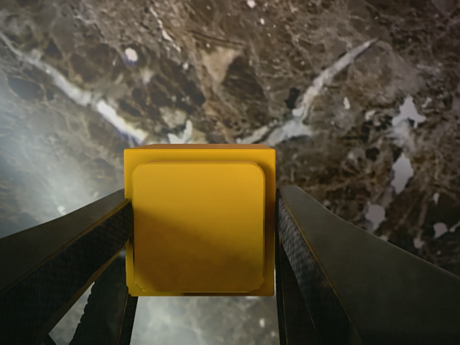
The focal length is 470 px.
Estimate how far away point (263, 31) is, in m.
0.190
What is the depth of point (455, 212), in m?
0.194
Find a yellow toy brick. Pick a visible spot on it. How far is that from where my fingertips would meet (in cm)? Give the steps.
Where the fingertips would meet: at (204, 213), depth ≈ 11.4 cm
Yellow toy brick: at (223, 187), depth ≈ 9.3 cm
Ahead = object depth - fingertip depth = 9.3 - 11.4 = -2.1 cm
Right of the fingertips ≈ 0.5 cm
Down from the fingertips ≈ -0.7 cm
Distance = √(ahead² + right² + down²) = √((-2.1)² + 0.5² + (-0.7)²) = 2.3 cm
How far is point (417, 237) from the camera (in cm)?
19.4
